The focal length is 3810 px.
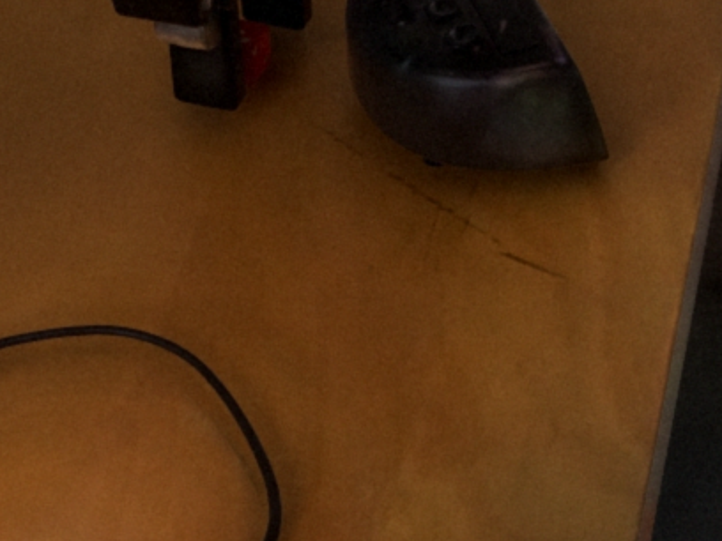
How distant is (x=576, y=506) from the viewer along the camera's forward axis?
1009mm

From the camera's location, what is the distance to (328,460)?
1028 mm

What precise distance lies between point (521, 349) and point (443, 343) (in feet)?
0.072

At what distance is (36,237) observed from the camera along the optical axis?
1116 mm

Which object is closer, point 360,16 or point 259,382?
point 259,382

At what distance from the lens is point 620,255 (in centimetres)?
109.7

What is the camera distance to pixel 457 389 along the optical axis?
1.050 meters

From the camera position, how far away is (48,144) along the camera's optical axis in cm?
115.4

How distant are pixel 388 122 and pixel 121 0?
0.088 metres

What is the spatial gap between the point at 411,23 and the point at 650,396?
0.489 ft

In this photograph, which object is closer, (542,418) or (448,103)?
(542,418)

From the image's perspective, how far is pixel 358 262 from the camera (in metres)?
1.099

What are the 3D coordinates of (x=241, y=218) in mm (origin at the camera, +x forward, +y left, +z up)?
(1119, 35, 15)

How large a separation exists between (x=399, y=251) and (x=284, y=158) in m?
0.060

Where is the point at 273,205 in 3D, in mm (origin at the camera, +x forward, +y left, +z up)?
(1124, 26, 19)

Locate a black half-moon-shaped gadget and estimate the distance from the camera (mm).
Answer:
[411,39], 1120 mm

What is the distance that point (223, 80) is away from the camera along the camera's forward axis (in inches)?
45.12
